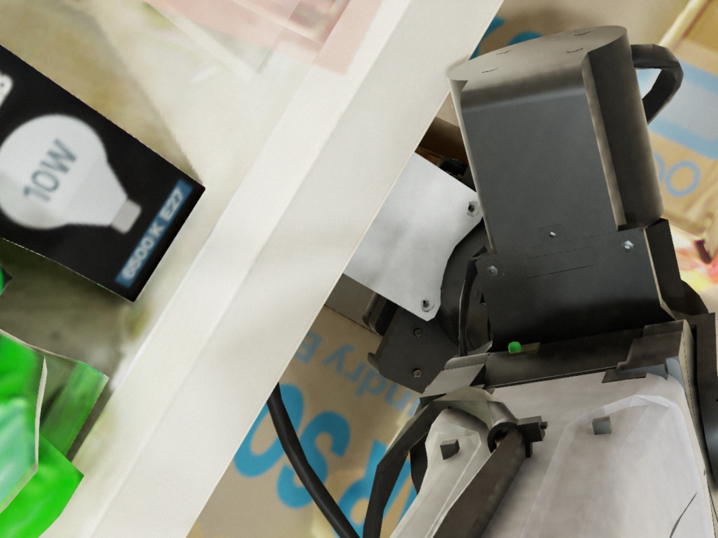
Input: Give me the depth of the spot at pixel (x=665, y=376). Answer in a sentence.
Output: The camera is separated from the spot at pixel (x=665, y=376) by 11.7 inches.
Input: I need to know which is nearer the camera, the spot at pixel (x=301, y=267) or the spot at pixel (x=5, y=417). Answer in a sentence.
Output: When the spot at pixel (x=301, y=267) and the spot at pixel (x=5, y=417) are compared by distance to the camera, the closer is the spot at pixel (x=5, y=417).
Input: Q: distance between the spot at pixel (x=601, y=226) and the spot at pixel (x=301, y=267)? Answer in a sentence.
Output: The spot at pixel (x=301, y=267) lies at a distance from the spot at pixel (x=601, y=226) of about 3.9 inches.
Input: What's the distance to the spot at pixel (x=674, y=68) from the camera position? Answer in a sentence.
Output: The spot at pixel (x=674, y=68) appears at a camera distance of 15.5 inches.
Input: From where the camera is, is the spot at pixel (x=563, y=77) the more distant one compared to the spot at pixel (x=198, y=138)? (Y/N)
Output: N
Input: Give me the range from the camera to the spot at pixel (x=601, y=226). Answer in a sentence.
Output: From the viewpoint of this photo, the spot at pixel (x=601, y=226) is 14.1 inches away.
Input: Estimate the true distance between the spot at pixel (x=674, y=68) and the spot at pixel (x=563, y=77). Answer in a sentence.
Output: The actual distance between the spot at pixel (x=674, y=68) and the spot at pixel (x=563, y=77) is close to 2.4 inches.
